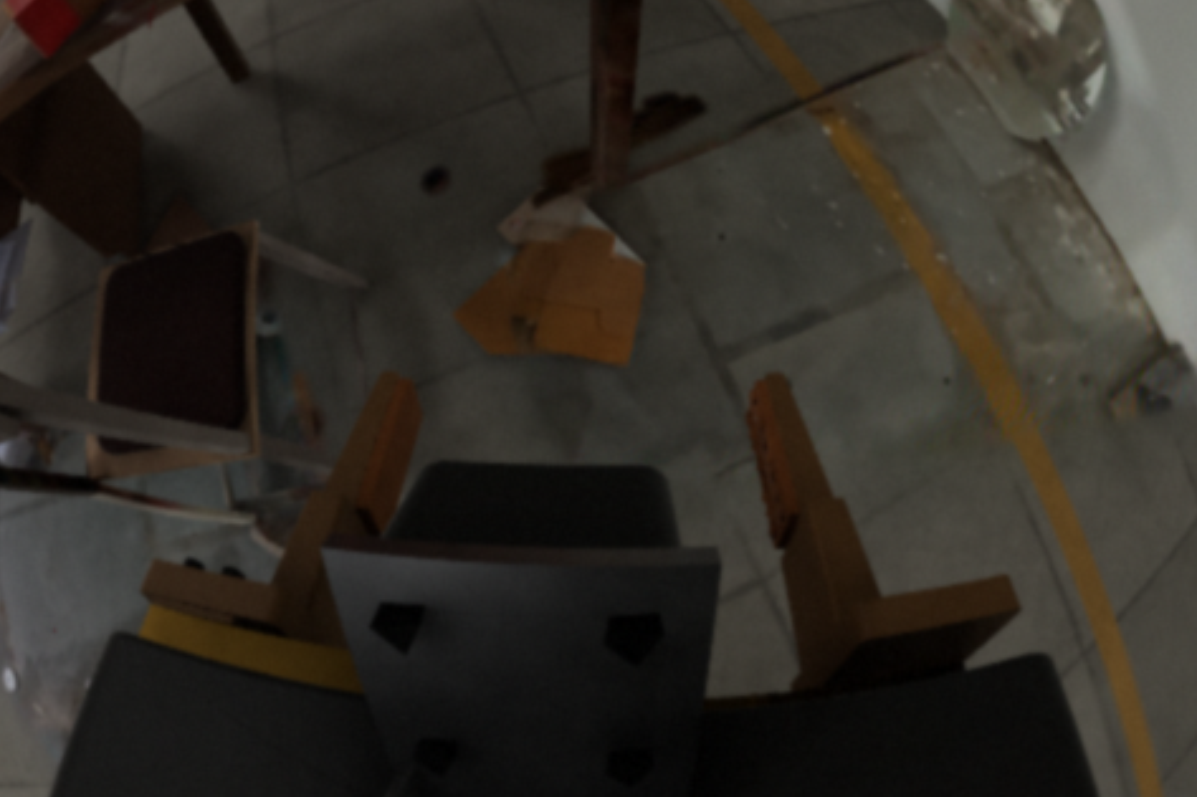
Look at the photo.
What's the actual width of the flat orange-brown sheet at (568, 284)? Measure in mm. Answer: Close to 300 millimeters.
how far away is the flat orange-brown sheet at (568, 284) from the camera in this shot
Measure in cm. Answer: It's 114.7 centimeters away.
